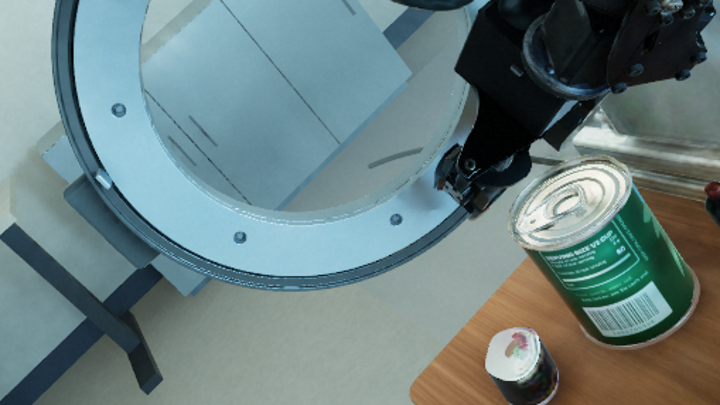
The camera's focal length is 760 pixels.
Q1. What is the distance between the spot at pixel (664, 43) and the large green tin can @ (594, 206), measured point to point in metres? Leave out the unit.
A1. 0.151

Q2. How much distance separates the camera from the spot at pixel (635, 37) in metres? Leave out the unit.
A2. 0.246

Q3. How far does the camera sit from the large green tin can @ (594, 206) in metres? Leave out the unit.
A3. 0.395

Q4. How far into the scene is the spot at pixel (623, 295), counting from the camera in metres? Leave out the unit.
A4. 0.398

Q5. Tell me the distance between the camera and the spot at pixel (707, 200). I need it in metres. Leave out the unit.
A5. 0.389

Q6. Which of the spot at pixel (500, 190) and the spot at pixel (683, 204) is at the front, depth-wise?
A6. spot at pixel (500, 190)

Q7. Let me know the depth of the spot at pixel (614, 84). I need it in metres. Leave out the unit.
A7. 0.276

Q8. Check whether the distance from the camera to the spot at pixel (664, 43) exceeds 0.2 metres.
A8. Yes.

